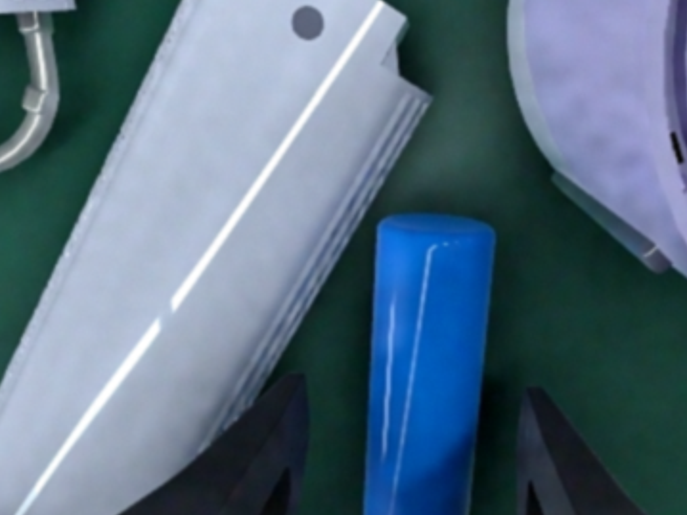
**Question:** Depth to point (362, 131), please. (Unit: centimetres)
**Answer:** It's 10.1 centimetres away.

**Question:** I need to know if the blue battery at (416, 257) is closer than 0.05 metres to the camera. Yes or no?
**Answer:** no

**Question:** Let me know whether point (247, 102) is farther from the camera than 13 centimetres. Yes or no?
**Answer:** no

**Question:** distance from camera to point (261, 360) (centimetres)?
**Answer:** Depth: 11.7 centimetres.

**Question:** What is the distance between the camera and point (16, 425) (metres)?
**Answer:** Looks like 0.121 metres.

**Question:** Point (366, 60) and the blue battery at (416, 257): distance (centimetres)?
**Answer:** It comes to 2.9 centimetres.

